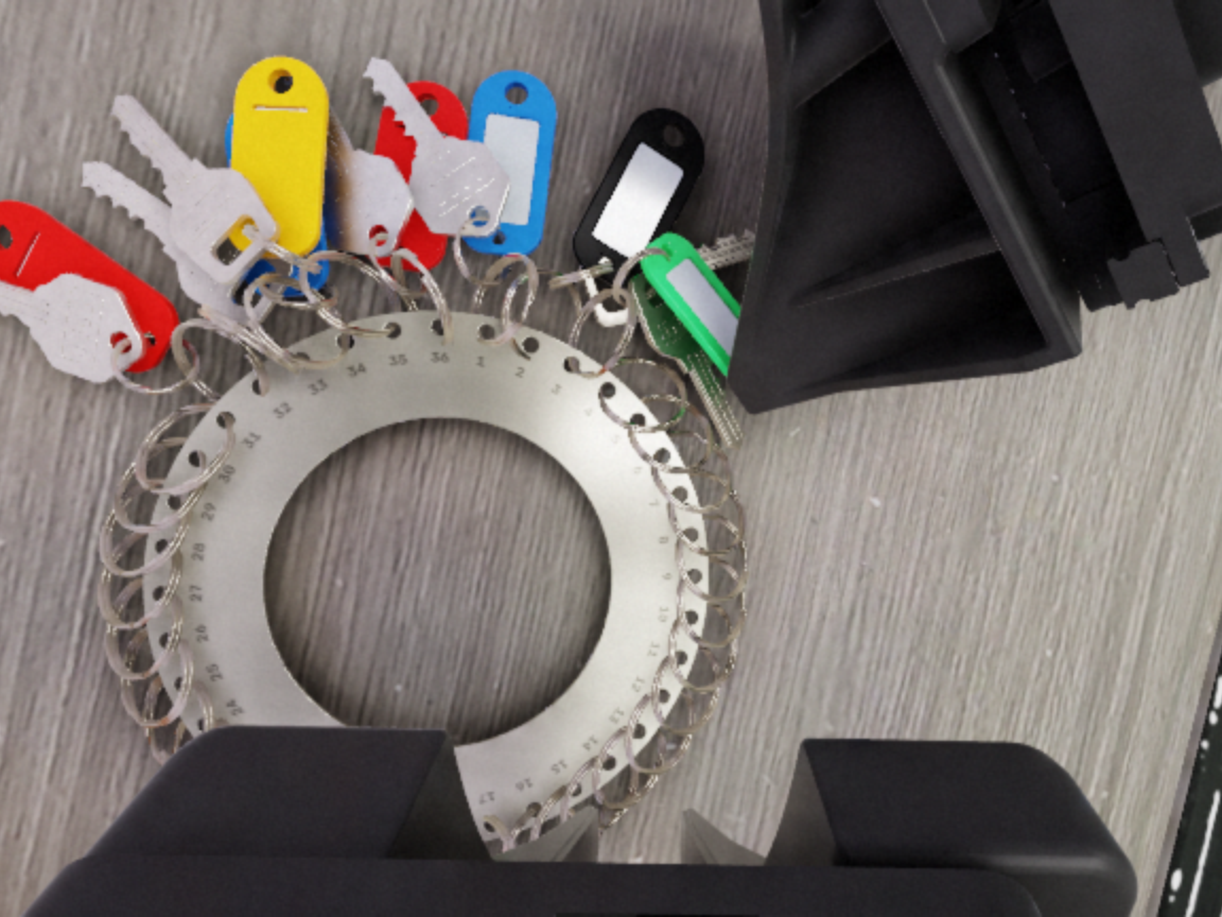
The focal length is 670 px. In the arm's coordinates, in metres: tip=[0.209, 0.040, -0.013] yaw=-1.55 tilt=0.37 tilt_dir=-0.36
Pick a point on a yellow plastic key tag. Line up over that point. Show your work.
Yellow plastic key tag: at (274, 158)
Going straight down, the gripper lands at: (625, 750)
Error right in the picture: about -0.090 m
Error up in the picture: about 0.152 m
Picture right, in the arm's axes = (cos(yaw), sin(yaw)) = (cos(-1.55), sin(-1.55)) = (0.021, -1.000)
Picture up, in the arm's axes = (-sin(yaw), cos(yaw)) = (1.000, 0.021)
Move = error right * picture right + error up * picture up = -0.090 * (0.021, -1.000) + 0.152 * (1.000, 0.021) = (0.150, 0.093) m
New position = tip + move = (0.209, 0.040) + (0.150, 0.093) = (0.359, 0.133) m
Length of the move = sqrt(0.150^2 + 0.093^2) = 0.176 m
Lined up already (within 0.02 m)? 0.176 >= 0.02, so no
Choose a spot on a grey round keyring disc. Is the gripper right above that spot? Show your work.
Grey round keyring disc: at (230, 669)
Going straight down, the gripper lands at: (625, 750)
Error right in the picture: about -0.100 m
Error up in the picture: about 0.025 m
Picture right, in the arm's axes = (cos(yaw), sin(yaw)) = (cos(-1.55), sin(-1.55)) = (0.021, -1.000)
Picture up, in the arm's axes = (-sin(yaw), cos(yaw)) = (1.000, 0.021)
Move = error right * picture right + error up * picture up = -0.100 * (0.021, -1.000) + 0.025 * (1.000, 0.021) = (0.023, 0.101) m
New position = tip + move = (0.209, 0.040) + (0.023, 0.101) = (0.232, 0.141) m
Length of the move = sqrt(0.023^2 + 0.101^2) = 0.104 m
Lined up (within 0.02 m)? 0.104 >= 0.02, so no
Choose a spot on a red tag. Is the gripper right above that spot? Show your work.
Red tag: at (455, 119)
Going straight down, the gripper lands at: (625, 750)
Error right in the picture: about -0.049 m
Error up in the picture: about 0.167 m
Picture right, in the arm's axes = (cos(yaw), sin(yaw)) = (cos(-1.55), sin(-1.55)) = (0.021, -1.000)
Picture up, in the arm's axes = (-sin(yaw), cos(yaw)) = (1.000, 0.021)
Move = error right * picture right + error up * picture up = -0.049 * (0.021, -1.000) + 0.167 * (1.000, 0.021) = (0.166, 0.053) m
New position = tip + move = (0.209, 0.040) + (0.166, 0.053) = (0.375, 0.093) m
Length of the move = sqrt(0.166^2 + 0.053^2) = 0.174 m
Lined up (within 0.02 m)? 0.174 >= 0.02, so no
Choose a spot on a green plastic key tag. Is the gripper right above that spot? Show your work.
Green plastic key tag: at (686, 296)
Going straight down, the gripper lands at: (625, 750)
Error right in the picture: about 0.012 m
Error up in the picture: about 0.123 m
Picture right, in the arm's axes = (cos(yaw), sin(yaw)) = (cos(-1.55), sin(-1.55)) = (0.021, -1.000)
Picture up, in the arm's axes = (-sin(yaw), cos(yaw)) = (1.000, 0.021)
Move = error right * picture right + error up * picture up = 0.012 * (0.021, -1.000) + 0.123 * (1.000, 0.021) = (0.123, -0.009) m
New position = tip + move = (0.209, 0.040) + (0.123, -0.009) = (0.332, 0.031) m
Length of the move = sqrt(0.123^2 + (-0.009)^2) = 0.123 m
Lined up (within 0.02 m)? 0.123 >= 0.02, so no
